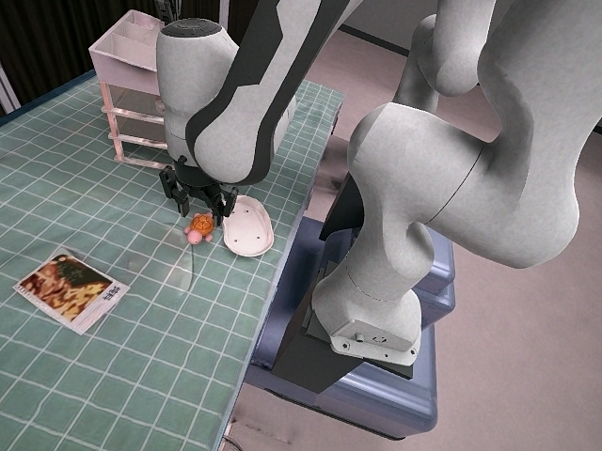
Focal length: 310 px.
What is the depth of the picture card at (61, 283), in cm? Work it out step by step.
True size ≈ 14.0 cm
Edge pixels: (36, 268), (106, 311)
Apparent size = sqrt((106 - 36)^2 + (311 - 268)^2) = 82 px
Distance from the camera = focal length * true size / apparent size = 310 * 14.0 / 82 = 52.9 cm
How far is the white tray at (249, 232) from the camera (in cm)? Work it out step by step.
True size ≈ 10.6 cm
Edge pixels: (221, 225), (271, 225)
Apparent size = 271 - 221 = 50 px
Distance from the camera = focal length * true size / apparent size = 310 * 10.6 / 50 = 65.7 cm
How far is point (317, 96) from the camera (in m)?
1.132
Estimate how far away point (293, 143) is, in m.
0.909
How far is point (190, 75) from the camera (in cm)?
35.7
